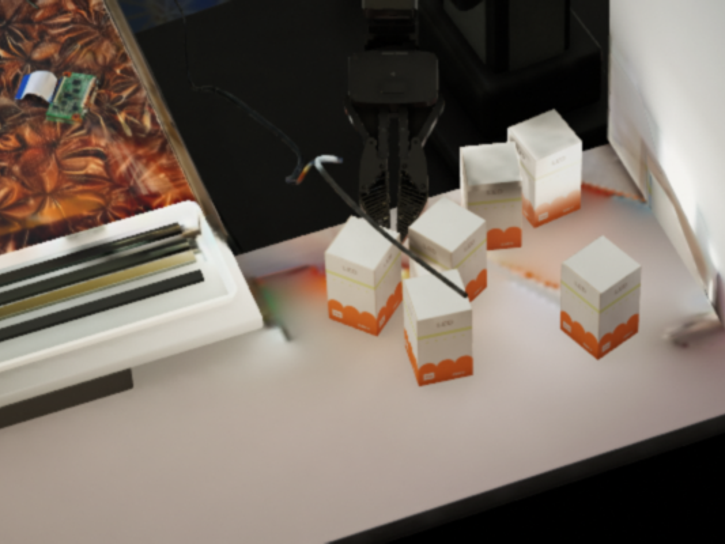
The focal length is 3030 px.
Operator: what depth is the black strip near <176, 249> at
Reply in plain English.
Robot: It's about 268cm away.
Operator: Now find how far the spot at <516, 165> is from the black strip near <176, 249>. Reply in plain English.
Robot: I'd say 31cm.
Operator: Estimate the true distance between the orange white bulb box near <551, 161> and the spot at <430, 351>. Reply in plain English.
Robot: They're about 22cm apart.
